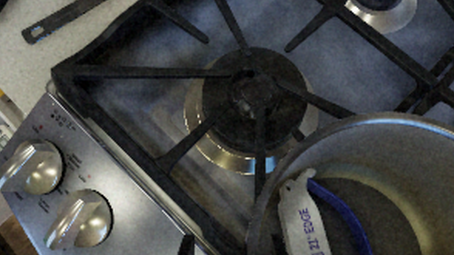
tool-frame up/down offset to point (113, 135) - up: 0.05 m
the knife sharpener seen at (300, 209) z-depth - 0.26 m
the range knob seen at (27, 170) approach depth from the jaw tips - 0.10 m
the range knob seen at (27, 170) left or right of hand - left
